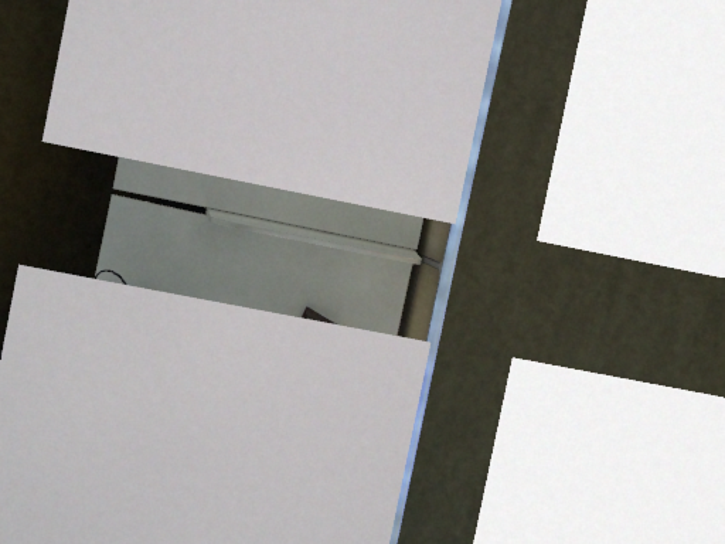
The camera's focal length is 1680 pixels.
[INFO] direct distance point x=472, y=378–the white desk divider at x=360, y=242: 1.07m
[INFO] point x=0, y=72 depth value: 4.97m
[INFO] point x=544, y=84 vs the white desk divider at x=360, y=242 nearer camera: the white desk divider at x=360, y=242
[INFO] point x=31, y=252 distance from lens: 5.03m
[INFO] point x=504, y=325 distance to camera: 5.25m
